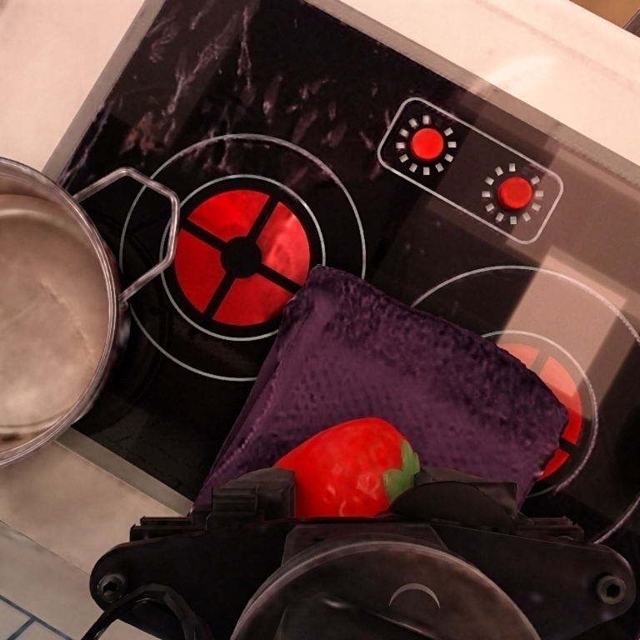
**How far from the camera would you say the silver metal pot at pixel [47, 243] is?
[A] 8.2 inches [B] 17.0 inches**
A

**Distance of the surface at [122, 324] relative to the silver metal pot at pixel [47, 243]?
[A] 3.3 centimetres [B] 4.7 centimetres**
B

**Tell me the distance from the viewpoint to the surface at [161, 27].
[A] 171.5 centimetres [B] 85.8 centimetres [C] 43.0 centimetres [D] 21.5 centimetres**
D

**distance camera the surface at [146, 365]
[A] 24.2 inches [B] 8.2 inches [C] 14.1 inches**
B

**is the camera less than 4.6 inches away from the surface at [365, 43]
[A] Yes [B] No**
B

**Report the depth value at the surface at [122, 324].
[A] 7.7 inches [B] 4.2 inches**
A

